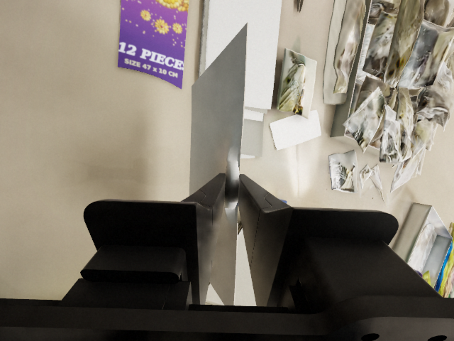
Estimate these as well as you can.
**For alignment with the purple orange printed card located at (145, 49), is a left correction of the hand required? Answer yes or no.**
yes

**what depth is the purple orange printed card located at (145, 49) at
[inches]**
It's 9.4 inches away.

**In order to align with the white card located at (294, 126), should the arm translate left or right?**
I'm going with right.

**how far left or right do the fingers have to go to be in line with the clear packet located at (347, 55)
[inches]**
10.1 inches right or so.

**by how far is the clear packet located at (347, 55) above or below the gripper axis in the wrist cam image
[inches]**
Estimate: 5.1 inches up.

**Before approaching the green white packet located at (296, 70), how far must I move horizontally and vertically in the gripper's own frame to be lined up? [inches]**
Move the gripper 5.2 inches right and 3.8 inches up.

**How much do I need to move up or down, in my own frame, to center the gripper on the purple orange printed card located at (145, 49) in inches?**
Moving 4.5 inches up aligns it.

